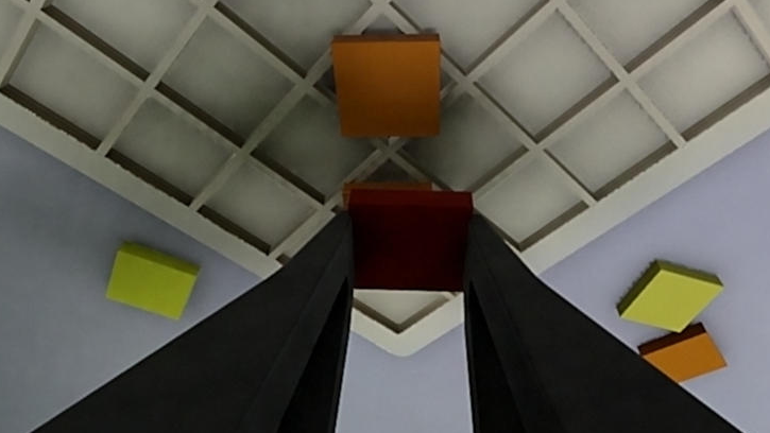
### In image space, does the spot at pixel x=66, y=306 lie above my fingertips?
No.

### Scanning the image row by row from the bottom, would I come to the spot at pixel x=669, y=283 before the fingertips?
Yes.

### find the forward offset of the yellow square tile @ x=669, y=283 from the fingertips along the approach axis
About 36 mm.

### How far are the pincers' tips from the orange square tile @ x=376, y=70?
About 40 mm.

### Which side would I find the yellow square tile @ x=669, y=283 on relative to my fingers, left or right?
Right.

